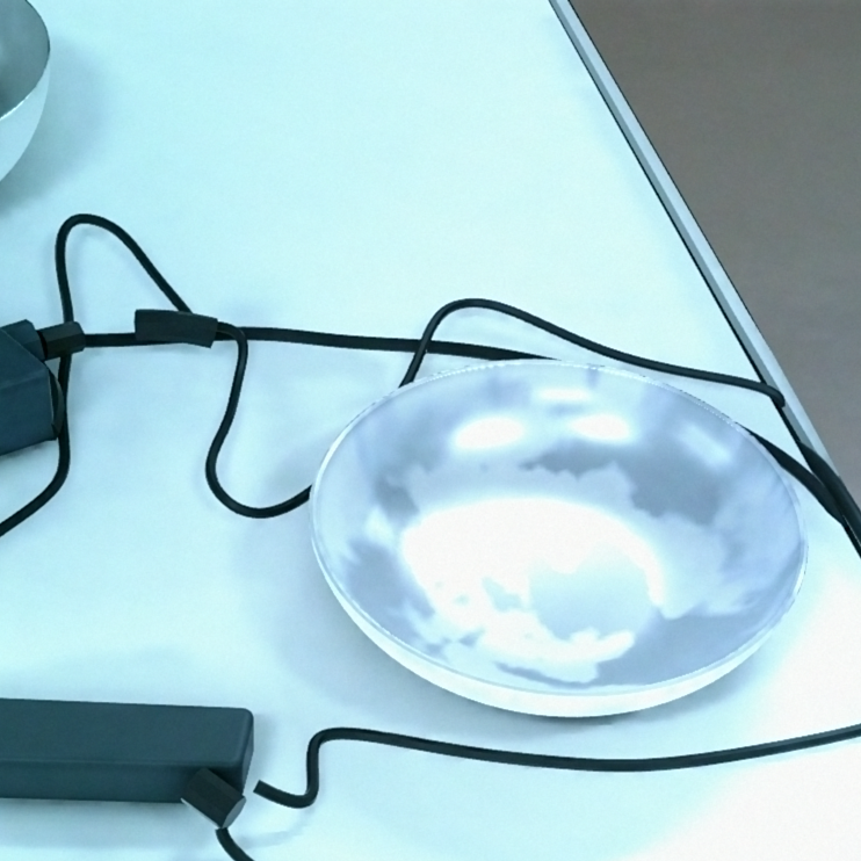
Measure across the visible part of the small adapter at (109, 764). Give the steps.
Actual span ≈ 2.8 cm
Edge pixels: (108, 801), (111, 702)
Apparent span = √((111 - 108)² + (801 - 702)²) = 99 px
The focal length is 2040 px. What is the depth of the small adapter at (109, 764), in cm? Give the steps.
Distance from the camera = focal length · actual span / apparent span = 2040 · 2.8 / 99 = 57.7 cm
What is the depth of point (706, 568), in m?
0.633
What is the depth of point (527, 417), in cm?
66.7
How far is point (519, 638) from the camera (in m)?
0.611
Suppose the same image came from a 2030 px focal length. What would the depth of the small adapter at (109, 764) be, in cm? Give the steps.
Distance from the camera = focal length · actual span / apparent span = 2030 · 2.8 / 99 = 57.4 cm
